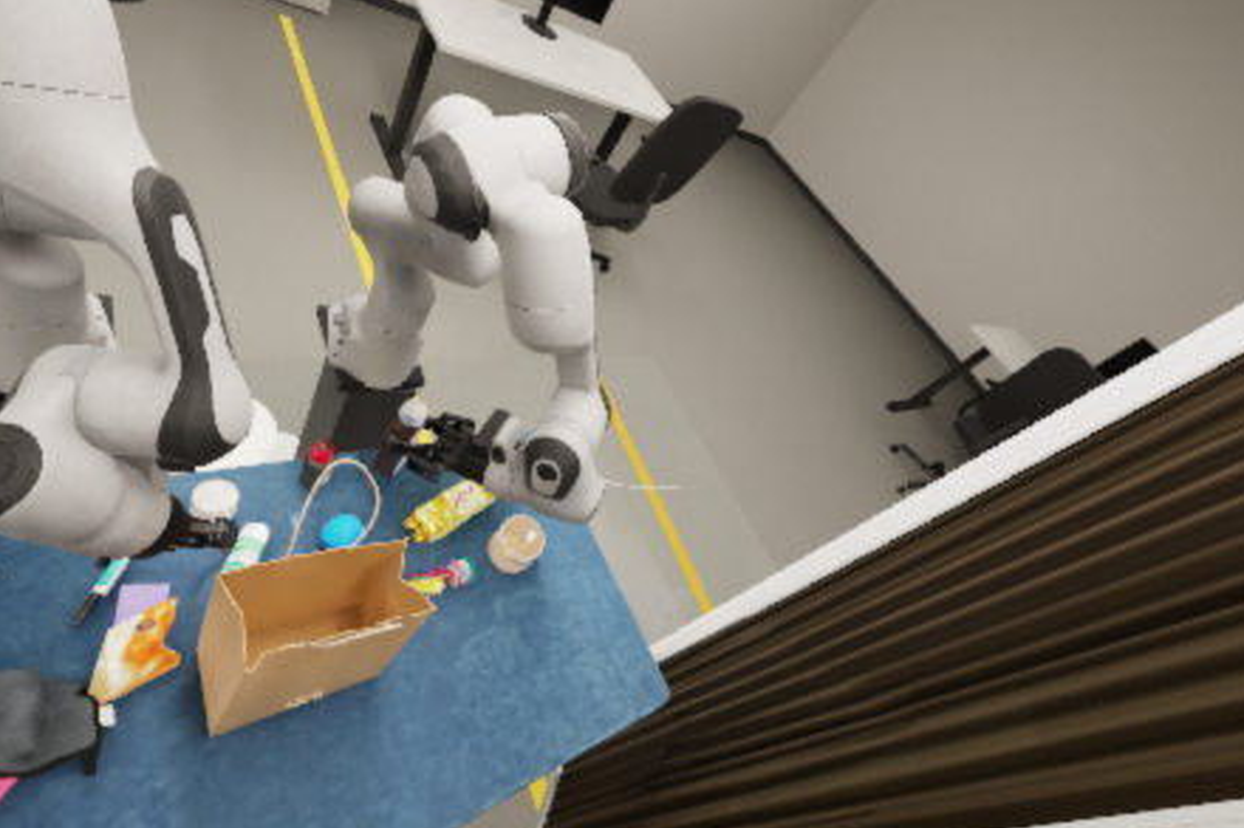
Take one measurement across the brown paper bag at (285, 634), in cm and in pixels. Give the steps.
Actual size ≈ 30.0 cm
Opposite edges: (206, 710), (382, 542)
Apparent size = √((382 − 206)² + (710 − 542)²) = 243 px
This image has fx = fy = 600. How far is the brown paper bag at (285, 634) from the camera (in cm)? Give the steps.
Depth = focal length × actual size / apparent size = 600 × 30.0 / 243 = 74.1 cm
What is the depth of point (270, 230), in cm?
228.1
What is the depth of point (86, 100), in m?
0.433
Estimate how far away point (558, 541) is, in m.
1.176
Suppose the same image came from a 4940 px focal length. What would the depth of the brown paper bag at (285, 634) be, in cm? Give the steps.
Depth = focal length × actual size / apparent size = 4940 × 30.0 / 243 = 609.9 cm
